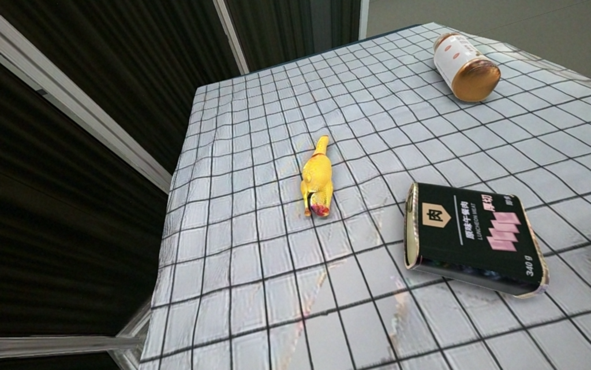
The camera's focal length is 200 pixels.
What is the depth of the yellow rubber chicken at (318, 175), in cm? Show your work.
True size ≈ 4.1 cm
Edge pixels: (302, 175), (331, 175)
Size in pixels = 331 − 302 = 29 px
Distance from the camera = focal length × true size / size in pixels = 200 × 4.1 / 29 = 28.3 cm
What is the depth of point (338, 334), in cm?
19.1
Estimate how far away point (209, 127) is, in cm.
44.6
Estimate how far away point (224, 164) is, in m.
0.364
